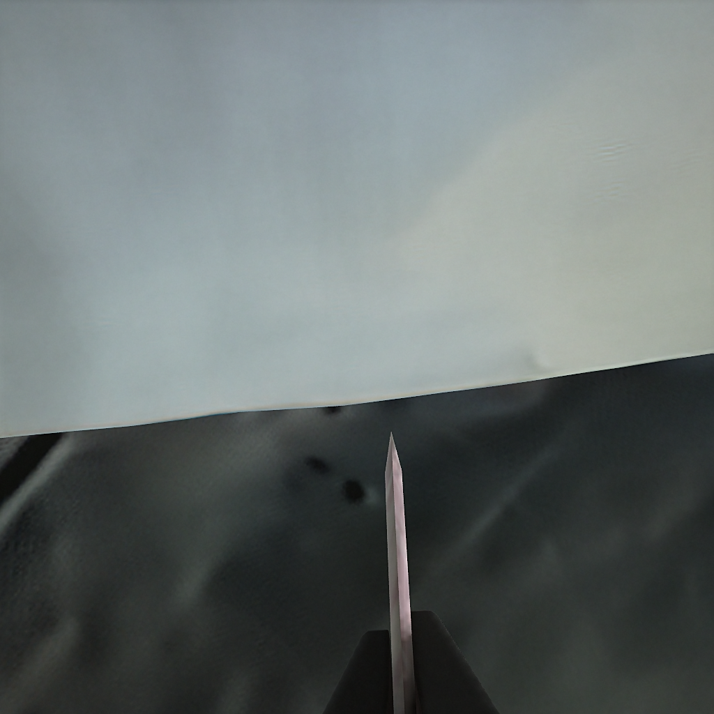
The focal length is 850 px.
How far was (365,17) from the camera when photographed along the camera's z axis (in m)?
0.195

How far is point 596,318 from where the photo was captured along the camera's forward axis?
322 millimetres

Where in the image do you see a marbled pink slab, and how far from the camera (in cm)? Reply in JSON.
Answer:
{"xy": [406, 676], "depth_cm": 8.2}

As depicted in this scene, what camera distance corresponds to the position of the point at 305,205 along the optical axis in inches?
9.41

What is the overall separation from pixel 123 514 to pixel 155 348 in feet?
0.815

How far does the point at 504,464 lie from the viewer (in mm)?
483

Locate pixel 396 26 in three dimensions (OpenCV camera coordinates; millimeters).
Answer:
(9, -77, 198)

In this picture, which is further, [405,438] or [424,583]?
[405,438]

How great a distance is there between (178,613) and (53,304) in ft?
0.821

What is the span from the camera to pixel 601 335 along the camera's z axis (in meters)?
0.332

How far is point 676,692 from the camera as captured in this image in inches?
16.00

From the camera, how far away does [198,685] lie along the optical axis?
42.2 cm

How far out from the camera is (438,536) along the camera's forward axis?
1.501ft

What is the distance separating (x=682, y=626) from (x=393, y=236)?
0.282 meters

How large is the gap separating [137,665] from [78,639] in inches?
1.51

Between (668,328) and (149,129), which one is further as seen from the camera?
(668,328)

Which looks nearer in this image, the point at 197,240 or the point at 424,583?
the point at 197,240

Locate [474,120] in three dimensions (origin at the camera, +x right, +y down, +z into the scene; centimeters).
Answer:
(3.2, -6.3, 22.8)
